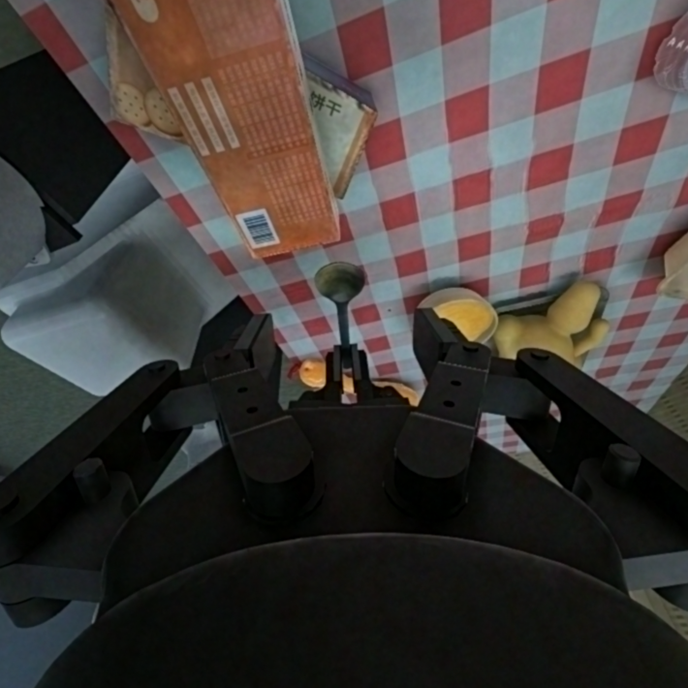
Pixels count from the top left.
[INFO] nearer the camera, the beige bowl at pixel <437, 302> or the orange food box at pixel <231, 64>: orange food box
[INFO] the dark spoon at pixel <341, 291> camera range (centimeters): 24.0
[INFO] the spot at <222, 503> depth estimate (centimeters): 6.3
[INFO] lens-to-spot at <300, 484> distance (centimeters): 5.8
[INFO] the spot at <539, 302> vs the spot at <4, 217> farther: spot at <539, 302>
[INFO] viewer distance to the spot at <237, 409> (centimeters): 7.7
